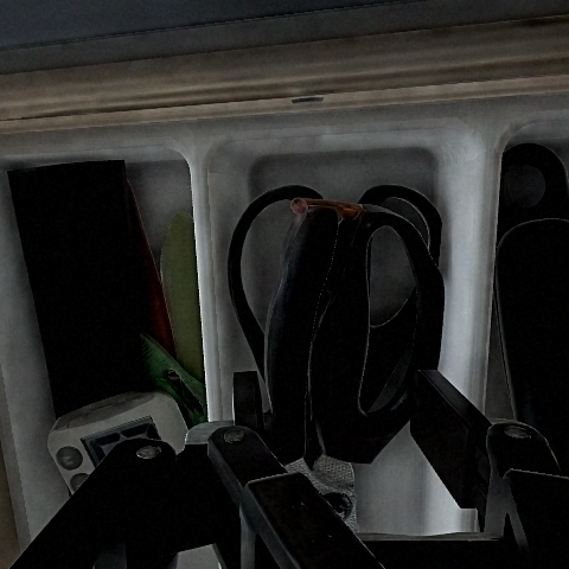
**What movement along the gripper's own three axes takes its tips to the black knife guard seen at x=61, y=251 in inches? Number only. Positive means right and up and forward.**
-4.1, 1.3, 2.8

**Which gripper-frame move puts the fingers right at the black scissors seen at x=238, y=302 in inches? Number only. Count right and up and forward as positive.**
-1.1, 0.7, 1.7

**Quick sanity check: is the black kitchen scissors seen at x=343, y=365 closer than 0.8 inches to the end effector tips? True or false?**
False

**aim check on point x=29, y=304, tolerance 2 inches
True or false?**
False

